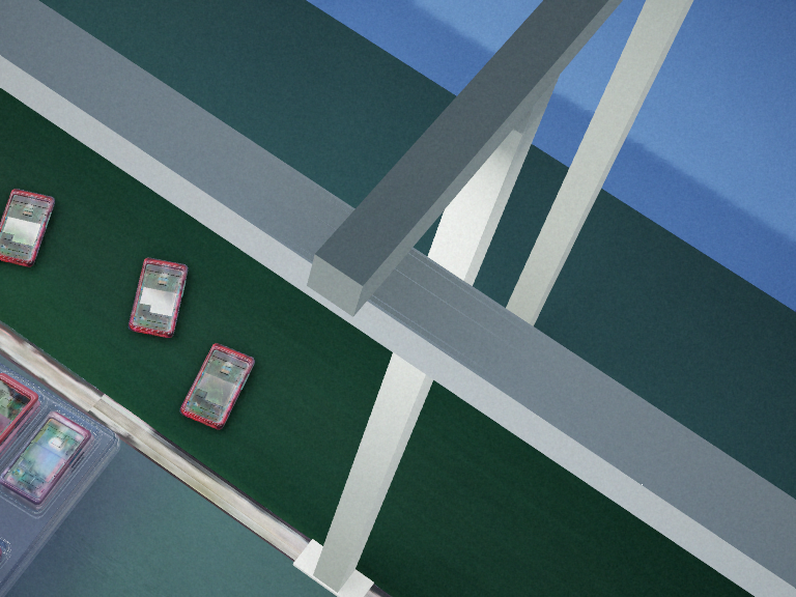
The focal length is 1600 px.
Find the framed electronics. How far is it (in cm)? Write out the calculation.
Position in the image: (28, 481)
Opposite edges: (17, 494), (73, 420)
Apparent size = √((73 − 17)² + (494 − 420)²) = 93 px
True size ≈ 12.4 cm
Distance from the camera = focal length × true size ÷ apparent size = 1600 × 12.4 ÷ 93 = 213.3 cm
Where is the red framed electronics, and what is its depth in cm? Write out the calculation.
Position in the image: (162, 279)
Opposite edges: (135, 292), (180, 303)
Apparent size = √((180 − 135)² + (303 − 292)²) = 46 px
True size ≈ 6.5 cm
Distance from the camera = focal length × true size ÷ apparent size = 1600 × 6.5 ÷ 46 = 226.1 cm
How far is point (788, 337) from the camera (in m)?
2.452
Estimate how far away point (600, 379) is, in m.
1.121
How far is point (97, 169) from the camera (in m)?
2.387
